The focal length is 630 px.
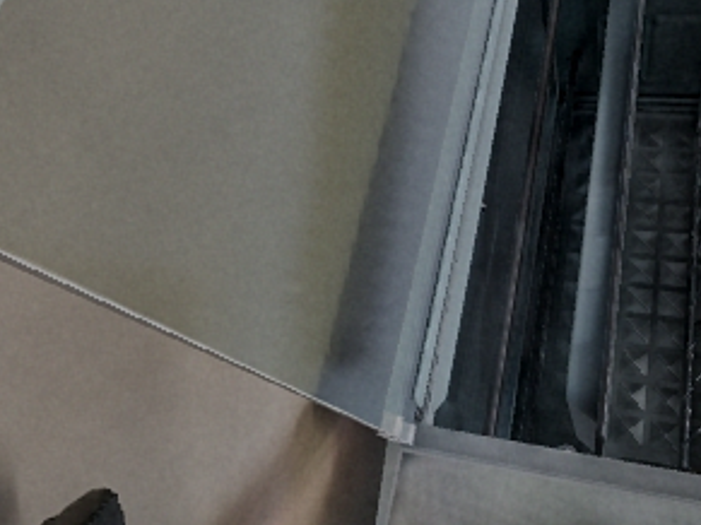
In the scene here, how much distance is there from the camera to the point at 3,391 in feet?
0.36

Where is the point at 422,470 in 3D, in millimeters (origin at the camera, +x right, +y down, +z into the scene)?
(27, 71, 217)

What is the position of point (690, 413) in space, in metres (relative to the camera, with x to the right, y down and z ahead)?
(0.240, 0.105, 0.412)

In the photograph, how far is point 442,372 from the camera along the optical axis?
9.41 inches

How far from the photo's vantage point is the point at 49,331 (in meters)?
0.12

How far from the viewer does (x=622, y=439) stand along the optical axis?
0.42 meters

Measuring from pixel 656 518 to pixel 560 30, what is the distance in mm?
382

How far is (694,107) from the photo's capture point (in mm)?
484

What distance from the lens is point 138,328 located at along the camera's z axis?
0.14 metres

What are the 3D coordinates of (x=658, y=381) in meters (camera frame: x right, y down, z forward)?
(0.225, 0.085, 0.426)

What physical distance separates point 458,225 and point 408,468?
0.09 meters

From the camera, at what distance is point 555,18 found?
341 millimetres

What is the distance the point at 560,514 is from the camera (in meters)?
0.20

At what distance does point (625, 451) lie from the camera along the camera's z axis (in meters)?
0.42
